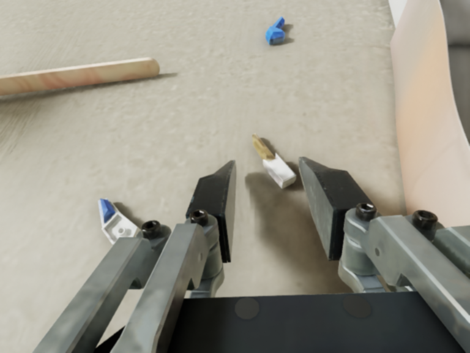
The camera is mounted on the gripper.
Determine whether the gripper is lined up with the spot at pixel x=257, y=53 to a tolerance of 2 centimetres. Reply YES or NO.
NO
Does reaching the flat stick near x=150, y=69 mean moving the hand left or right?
Left
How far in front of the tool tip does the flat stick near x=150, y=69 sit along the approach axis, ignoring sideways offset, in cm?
7.9 centimetres
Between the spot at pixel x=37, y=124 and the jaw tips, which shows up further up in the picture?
The spot at pixel x=37, y=124
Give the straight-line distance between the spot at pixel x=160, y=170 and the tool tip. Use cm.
6.2 centimetres
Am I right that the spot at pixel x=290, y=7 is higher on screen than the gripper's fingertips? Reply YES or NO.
YES
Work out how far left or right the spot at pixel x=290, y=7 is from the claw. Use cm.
Right 2.7 centimetres
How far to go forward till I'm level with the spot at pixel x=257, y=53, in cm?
9.8 centimetres
